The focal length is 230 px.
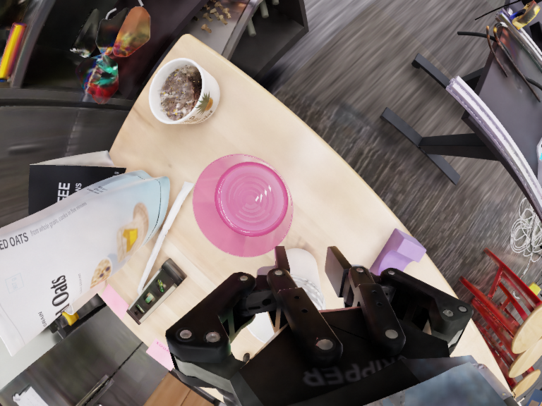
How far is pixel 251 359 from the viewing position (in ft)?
0.212

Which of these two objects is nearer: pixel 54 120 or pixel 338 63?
pixel 54 120

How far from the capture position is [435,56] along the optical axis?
94.7cm

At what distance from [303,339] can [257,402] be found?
2.6 cm

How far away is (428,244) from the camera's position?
1.203m

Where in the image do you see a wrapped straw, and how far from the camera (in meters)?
(166, 225), 0.326 meters

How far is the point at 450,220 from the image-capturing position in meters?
1.140

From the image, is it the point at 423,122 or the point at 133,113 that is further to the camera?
the point at 423,122

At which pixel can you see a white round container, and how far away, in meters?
[203,102], 0.238 meters

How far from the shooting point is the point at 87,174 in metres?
0.287

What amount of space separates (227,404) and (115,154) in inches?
23.22

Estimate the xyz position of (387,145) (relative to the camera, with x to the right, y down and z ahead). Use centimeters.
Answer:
(64.3, -31.7, 114.9)

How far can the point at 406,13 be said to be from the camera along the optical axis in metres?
0.917

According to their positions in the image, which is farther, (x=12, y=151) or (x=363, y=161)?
(x=363, y=161)

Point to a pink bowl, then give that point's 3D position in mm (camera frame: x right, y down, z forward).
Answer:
(238, 199), at (-42, -4, 301)

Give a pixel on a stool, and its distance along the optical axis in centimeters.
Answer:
(512, 280), 75.5 centimeters

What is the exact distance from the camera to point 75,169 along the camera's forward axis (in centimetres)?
26.5

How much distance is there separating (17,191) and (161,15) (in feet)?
2.175

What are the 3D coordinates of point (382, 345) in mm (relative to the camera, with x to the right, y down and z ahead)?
(37, 48, 62)

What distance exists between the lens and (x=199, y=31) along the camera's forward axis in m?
0.665

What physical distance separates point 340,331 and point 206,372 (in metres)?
0.052
